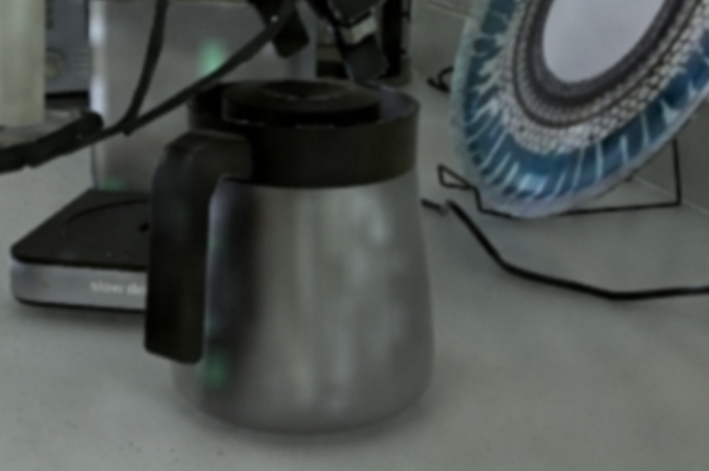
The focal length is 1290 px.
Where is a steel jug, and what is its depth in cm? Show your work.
Position in the image: (299, 221)
Opposite edges: (285, 436), (296, 127)
Apparent size = √((296 − 285)² + (436 − 127)²) = 309 px
Real size ≈ 16.8 cm
Distance from the camera = focal length × real size ÷ apparent size = 1290 × 16.8 ÷ 309 = 70.1 cm
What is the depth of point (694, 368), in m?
0.810
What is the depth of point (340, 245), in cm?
68.7
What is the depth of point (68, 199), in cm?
114.1
